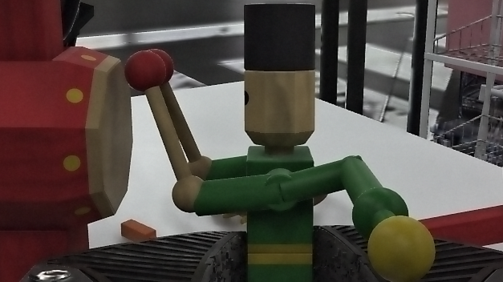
> Gripper needs to go left or right to reach the red bent bar at (x=463, y=230)?
right
> distance camera the red bent bar at (x=463, y=230)
Answer in centimetres. Roughly is fine.
44
